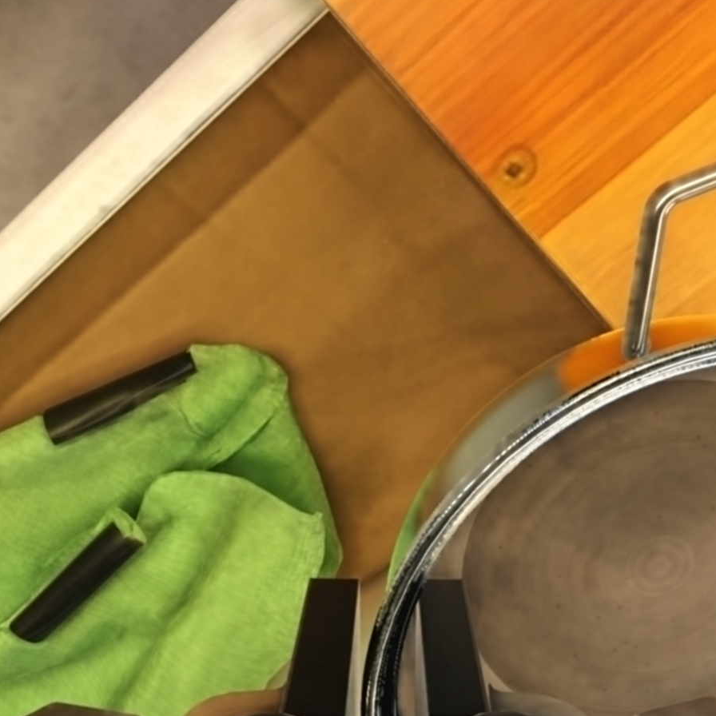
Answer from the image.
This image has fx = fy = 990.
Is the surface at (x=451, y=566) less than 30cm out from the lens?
yes
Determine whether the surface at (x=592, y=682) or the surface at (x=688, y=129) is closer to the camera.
the surface at (x=592, y=682)
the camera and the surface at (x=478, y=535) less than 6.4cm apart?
no
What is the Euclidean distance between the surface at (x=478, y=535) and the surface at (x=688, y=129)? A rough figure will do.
9cm
